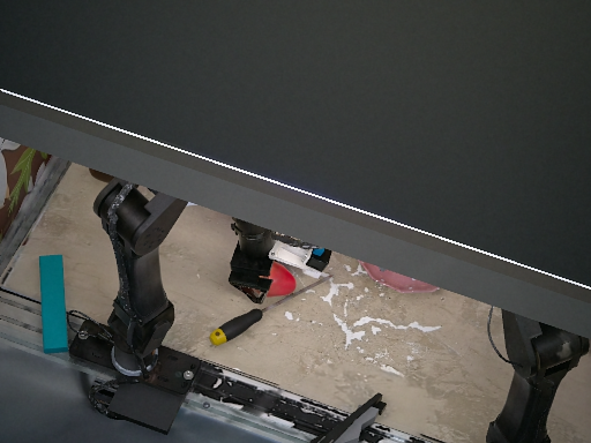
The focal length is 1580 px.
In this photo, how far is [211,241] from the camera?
2614mm

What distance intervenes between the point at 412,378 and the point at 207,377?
323 mm

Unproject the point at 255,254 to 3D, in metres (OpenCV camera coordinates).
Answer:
(-0.062, 0.051, 2.442)

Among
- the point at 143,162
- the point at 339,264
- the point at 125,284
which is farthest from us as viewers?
the point at 339,264

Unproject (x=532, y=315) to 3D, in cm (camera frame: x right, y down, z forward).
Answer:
(22.5, 8.9, 149.7)

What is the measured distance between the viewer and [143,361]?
239.1cm

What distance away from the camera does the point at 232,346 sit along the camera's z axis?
249.8 cm

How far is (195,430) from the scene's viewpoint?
2.40m

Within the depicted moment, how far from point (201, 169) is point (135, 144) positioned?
0.07 m

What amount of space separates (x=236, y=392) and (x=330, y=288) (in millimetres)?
250

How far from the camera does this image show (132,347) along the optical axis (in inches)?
93.15

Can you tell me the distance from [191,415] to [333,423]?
0.718 ft

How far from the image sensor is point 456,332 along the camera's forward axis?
8.328 ft

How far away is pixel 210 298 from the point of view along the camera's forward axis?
2549 millimetres

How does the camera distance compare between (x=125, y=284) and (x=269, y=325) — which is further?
(x=269, y=325)

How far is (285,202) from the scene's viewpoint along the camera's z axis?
150.0 cm

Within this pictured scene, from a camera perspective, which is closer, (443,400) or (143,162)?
(143,162)

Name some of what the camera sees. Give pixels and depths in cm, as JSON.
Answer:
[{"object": "screwdriver", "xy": [226, 331], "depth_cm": 248.0}]
